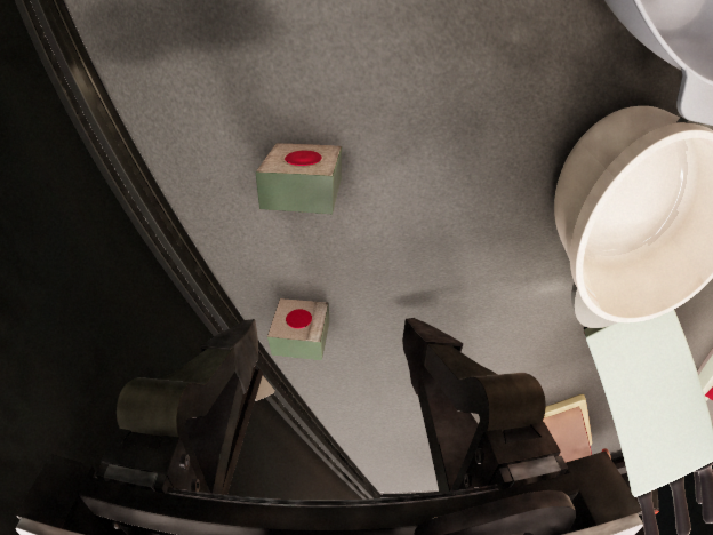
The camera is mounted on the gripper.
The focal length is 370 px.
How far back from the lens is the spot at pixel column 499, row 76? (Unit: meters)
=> Around 0.158 m.
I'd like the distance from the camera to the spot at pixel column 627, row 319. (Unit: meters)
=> About 0.178 m from the camera.
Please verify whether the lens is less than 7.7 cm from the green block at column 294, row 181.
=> no
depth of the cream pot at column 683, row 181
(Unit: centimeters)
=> 17.0 cm, roughly.
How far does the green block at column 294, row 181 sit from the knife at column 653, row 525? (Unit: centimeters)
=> It's about 34.6 cm.
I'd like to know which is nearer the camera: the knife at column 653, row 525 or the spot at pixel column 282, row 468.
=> The knife at column 653, row 525, I think.
